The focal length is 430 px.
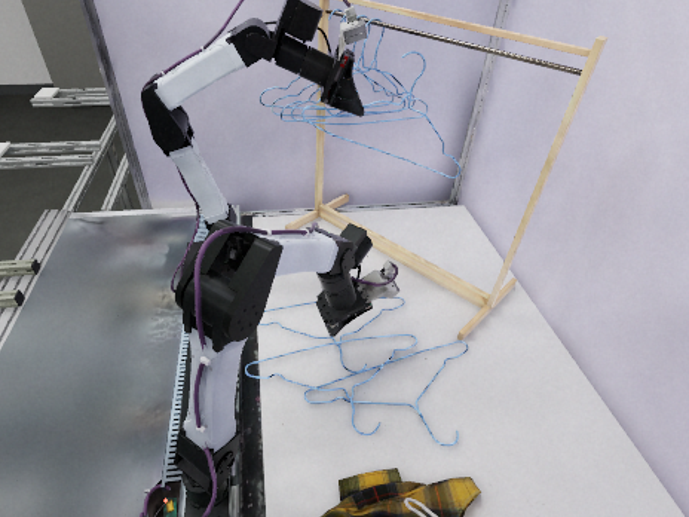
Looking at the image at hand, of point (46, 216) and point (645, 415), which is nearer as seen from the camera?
point (645, 415)

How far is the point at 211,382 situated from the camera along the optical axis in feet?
1.761

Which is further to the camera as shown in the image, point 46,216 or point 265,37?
point 46,216

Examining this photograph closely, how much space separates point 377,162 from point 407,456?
0.914 metres

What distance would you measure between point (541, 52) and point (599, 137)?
29.8 centimetres

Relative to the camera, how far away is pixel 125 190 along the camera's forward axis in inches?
74.26

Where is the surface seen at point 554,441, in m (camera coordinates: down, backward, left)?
(0.353, -0.823, -0.400)

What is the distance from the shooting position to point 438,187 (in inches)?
59.01

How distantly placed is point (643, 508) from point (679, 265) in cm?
41.8

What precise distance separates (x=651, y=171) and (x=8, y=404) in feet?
4.166

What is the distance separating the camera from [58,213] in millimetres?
1325

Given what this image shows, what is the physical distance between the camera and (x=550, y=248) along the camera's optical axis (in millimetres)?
1065

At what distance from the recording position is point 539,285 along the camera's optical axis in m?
1.110

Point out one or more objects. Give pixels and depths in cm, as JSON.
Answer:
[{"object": "wooden clothes rack", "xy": [412, 257], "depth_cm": 117.3}]

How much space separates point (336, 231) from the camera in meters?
1.325

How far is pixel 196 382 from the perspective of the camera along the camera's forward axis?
536mm

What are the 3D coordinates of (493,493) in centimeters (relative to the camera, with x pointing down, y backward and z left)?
(41.1, -73.7, -25.8)

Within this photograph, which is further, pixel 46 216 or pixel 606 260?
pixel 46 216
